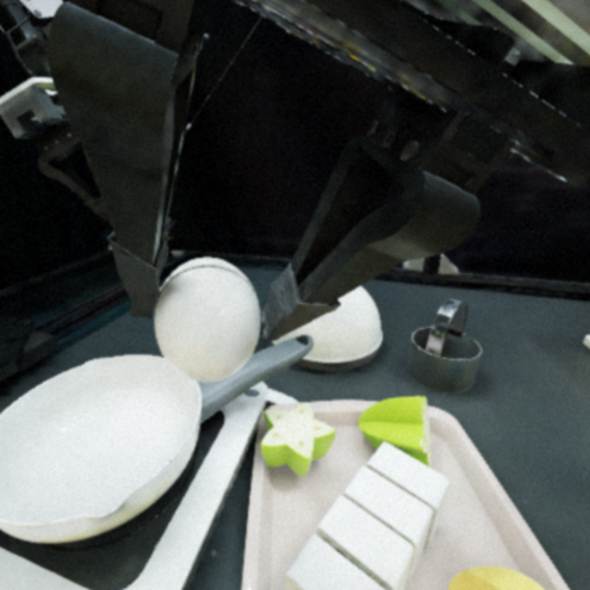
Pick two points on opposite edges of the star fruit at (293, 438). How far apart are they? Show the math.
True size ≈ 4.6 cm
Edge pixels: (265, 410), (315, 460)
Apparent size = √((315 - 265)² + (460 - 410)²) = 71 px
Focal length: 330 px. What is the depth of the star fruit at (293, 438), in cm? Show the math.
Depth = focal length × true size / apparent size = 330 × 4.6 / 71 = 21.4 cm
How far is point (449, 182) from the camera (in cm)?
8.4
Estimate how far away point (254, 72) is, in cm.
50.0
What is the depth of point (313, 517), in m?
0.19
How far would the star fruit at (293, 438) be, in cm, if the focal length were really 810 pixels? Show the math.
Depth = focal length × true size / apparent size = 810 × 4.6 / 71 = 52.5 cm
